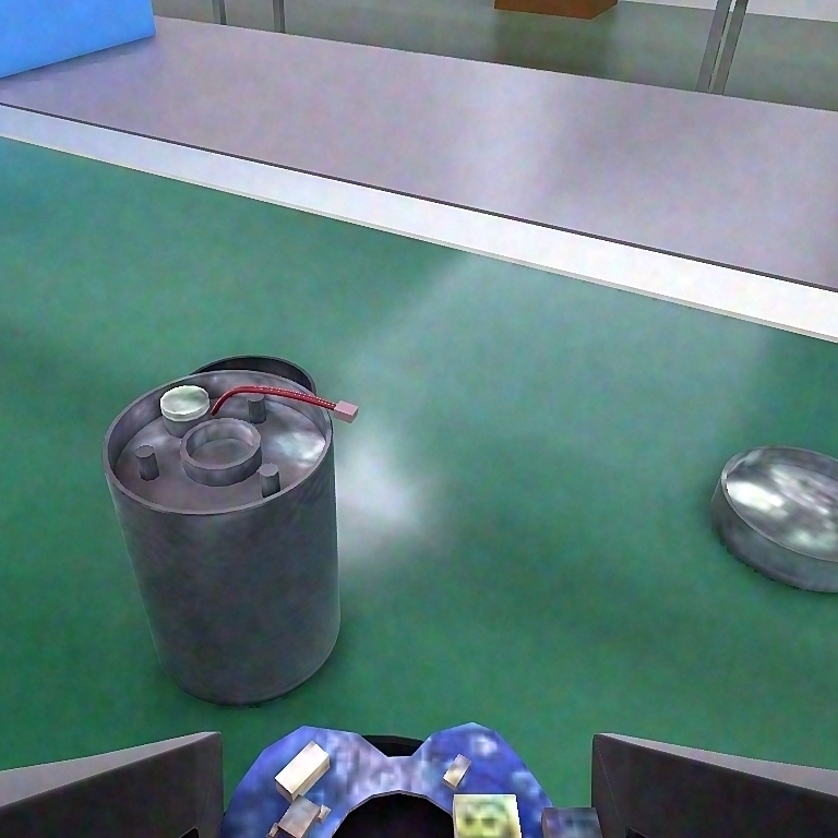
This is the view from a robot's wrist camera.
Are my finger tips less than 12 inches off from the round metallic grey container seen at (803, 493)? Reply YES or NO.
YES

